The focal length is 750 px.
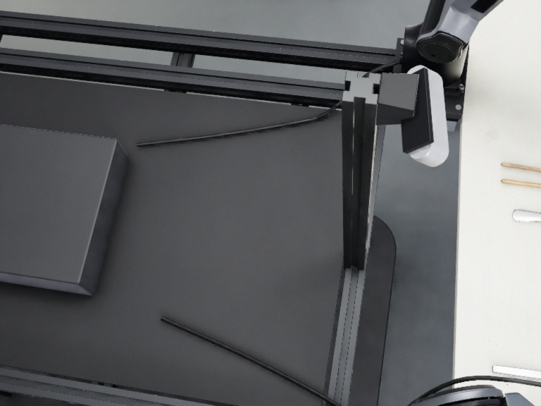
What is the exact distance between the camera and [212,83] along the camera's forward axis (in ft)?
3.970

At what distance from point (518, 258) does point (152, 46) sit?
2.234ft

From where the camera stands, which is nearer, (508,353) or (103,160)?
(508,353)

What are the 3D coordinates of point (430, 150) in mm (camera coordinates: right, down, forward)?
(132, -43, 621)

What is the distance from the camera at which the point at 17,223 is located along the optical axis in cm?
110.6

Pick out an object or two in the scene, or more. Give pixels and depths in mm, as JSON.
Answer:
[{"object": "metal table knife", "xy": [530, 372], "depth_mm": 1007}, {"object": "metal fork", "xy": [521, 214], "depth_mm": 1087}, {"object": "black wire", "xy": [261, 363], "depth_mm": 1062}]

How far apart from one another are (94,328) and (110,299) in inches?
1.91

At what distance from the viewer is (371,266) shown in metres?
1.657

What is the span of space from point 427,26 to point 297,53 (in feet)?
0.880

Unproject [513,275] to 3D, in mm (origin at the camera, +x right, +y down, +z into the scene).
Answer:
(343, 102, 1061)

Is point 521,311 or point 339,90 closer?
point 521,311

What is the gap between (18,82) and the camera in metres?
1.274

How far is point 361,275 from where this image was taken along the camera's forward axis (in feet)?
3.631

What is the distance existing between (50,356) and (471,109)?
0.734 m

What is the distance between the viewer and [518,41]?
1.192 m

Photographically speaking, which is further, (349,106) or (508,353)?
(508,353)

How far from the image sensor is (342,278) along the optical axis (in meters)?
1.653

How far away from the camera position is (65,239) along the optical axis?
1089 mm
